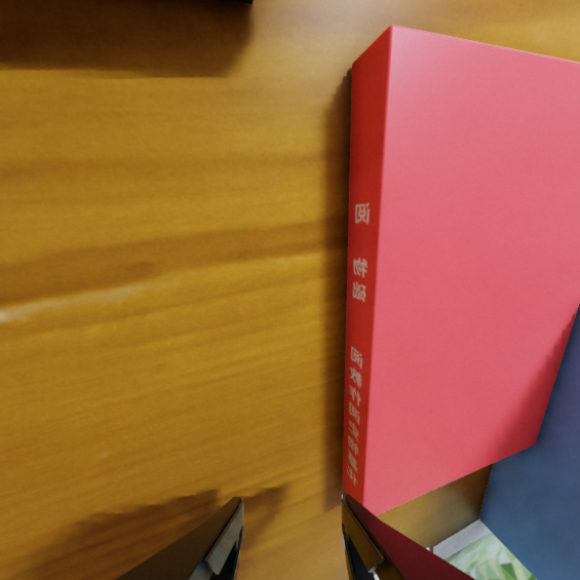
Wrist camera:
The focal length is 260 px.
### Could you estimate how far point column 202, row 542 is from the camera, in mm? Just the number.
81

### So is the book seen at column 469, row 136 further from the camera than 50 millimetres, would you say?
yes

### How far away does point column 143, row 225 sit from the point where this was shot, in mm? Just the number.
101

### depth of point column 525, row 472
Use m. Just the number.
0.210

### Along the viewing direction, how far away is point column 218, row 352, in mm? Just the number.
124

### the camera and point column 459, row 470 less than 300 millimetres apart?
yes

